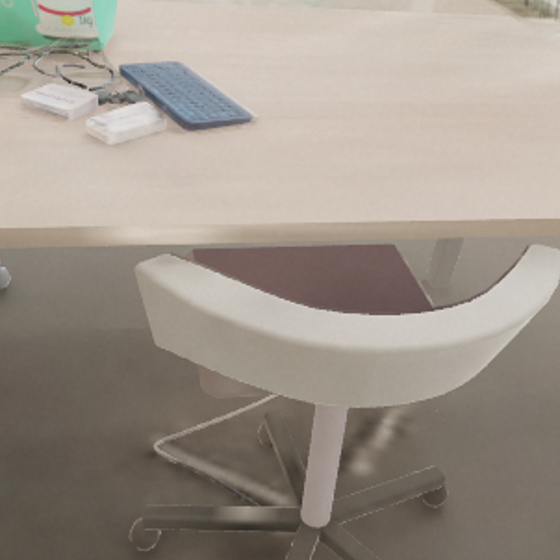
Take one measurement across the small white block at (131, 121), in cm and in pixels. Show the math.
Real span ≈ 11.2 cm
Opposite edges: (91, 133), (159, 113)
Span in the image = sqrt((159 - 91)^2 + (133 - 113)^2) = 71 px
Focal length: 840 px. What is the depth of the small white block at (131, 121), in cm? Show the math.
Depth = focal length * real span / span in the image = 840 * 11.2 / 71 = 132.5 cm
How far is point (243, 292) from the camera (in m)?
1.011
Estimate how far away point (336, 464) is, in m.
1.391
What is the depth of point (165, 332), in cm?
109.7
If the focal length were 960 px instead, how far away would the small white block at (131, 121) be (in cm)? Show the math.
Depth = focal length * real span / span in the image = 960 * 11.2 / 71 = 151.4 cm
